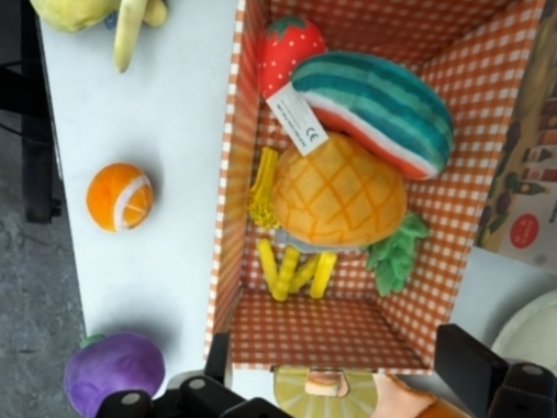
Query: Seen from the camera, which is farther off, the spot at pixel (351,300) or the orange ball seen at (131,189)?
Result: the spot at pixel (351,300)
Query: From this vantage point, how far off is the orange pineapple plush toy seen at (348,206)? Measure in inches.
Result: 10.2in
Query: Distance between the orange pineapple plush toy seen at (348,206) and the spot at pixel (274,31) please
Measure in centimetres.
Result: 13.3cm
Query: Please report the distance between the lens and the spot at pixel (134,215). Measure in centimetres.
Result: 29.6cm
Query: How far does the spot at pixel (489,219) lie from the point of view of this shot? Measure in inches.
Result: 12.8in
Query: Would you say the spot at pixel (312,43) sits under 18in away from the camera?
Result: yes
